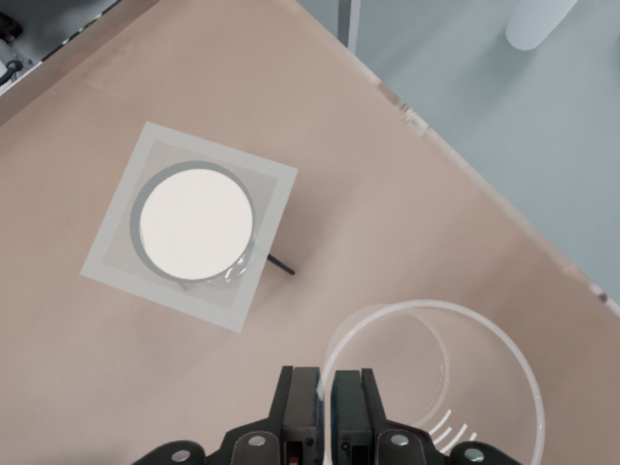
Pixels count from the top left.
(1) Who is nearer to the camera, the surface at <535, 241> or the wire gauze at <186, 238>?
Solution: The wire gauze at <186, 238>.
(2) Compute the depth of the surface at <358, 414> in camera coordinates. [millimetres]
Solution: 125 millimetres.
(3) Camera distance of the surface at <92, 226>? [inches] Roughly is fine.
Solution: Depth: 17 inches.
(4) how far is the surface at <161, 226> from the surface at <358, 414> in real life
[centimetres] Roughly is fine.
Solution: 22 centimetres or so.
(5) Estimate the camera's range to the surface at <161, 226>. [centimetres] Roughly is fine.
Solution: The depth is 29 centimetres.
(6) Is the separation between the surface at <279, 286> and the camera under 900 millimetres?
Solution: Yes.
